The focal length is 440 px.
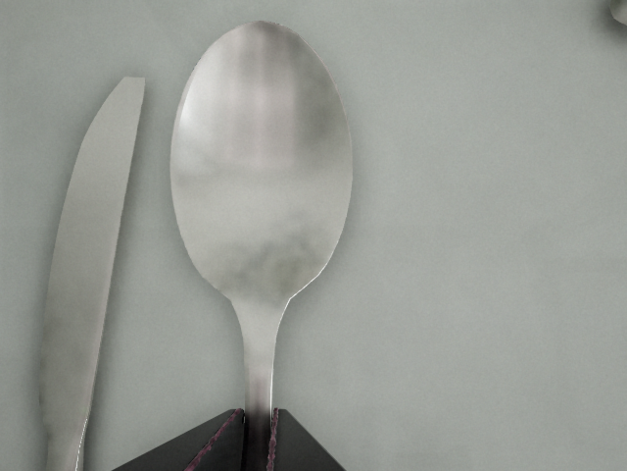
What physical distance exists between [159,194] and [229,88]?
0.044 meters

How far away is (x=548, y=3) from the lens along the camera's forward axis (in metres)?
0.155

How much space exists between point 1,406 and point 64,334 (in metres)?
0.026

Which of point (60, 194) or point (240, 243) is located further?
point (60, 194)

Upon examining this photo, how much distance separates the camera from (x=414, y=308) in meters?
0.126

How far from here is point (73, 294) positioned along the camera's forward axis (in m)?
0.125

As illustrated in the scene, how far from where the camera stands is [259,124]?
0.377 feet

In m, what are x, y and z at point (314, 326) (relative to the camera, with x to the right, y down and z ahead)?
(0.000, 0.026, 0.125)

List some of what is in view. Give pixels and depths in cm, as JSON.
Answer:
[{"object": "silver knife", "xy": [105, 157], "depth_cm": 13.7}, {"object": "silver spoon", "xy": [224, 156], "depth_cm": 11.2}]

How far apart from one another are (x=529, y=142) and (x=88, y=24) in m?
0.156

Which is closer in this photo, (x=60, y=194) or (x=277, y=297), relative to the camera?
(x=277, y=297)

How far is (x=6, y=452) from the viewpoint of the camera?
0.117 meters

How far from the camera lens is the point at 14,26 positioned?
0.156m

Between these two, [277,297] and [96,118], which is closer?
[277,297]

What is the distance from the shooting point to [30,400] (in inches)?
4.75

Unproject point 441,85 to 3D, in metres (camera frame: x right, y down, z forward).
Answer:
(0.042, -0.050, 0.146)

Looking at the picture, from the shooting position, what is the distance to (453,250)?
0.130m

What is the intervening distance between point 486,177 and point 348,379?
74 millimetres
